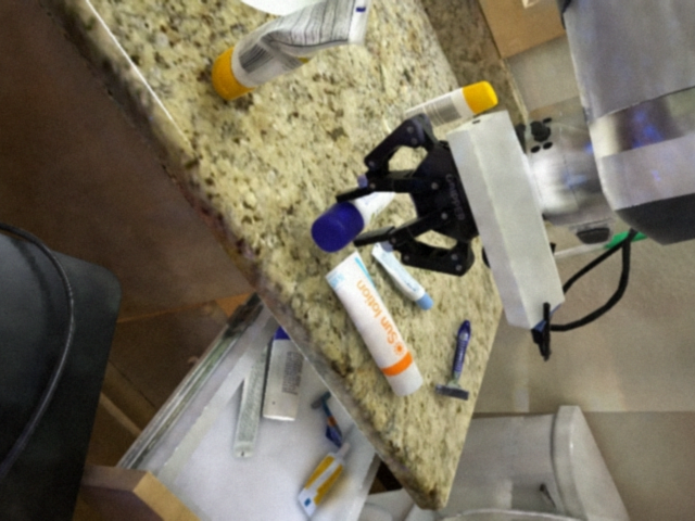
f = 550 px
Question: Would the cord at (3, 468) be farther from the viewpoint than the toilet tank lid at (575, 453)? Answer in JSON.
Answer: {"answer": false}

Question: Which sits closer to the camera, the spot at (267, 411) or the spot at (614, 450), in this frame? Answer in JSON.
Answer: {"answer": "spot at (267, 411)"}

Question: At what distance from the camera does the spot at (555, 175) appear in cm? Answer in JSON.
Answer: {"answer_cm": 35.1}

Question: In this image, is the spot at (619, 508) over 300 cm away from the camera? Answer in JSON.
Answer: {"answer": false}

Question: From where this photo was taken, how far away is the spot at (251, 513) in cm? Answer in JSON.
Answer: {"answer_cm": 56.9}

